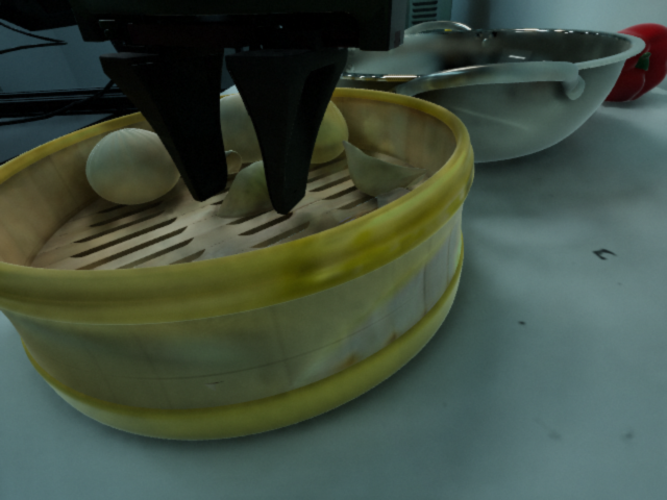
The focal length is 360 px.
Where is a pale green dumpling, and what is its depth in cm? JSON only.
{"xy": [367, 172], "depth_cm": 18.8}
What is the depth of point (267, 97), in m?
0.125
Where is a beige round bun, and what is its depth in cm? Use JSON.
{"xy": [133, 173], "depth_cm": 18.7}
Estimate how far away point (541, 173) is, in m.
0.262
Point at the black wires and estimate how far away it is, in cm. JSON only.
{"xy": [49, 115], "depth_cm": 56.7}
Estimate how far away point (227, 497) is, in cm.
10.5
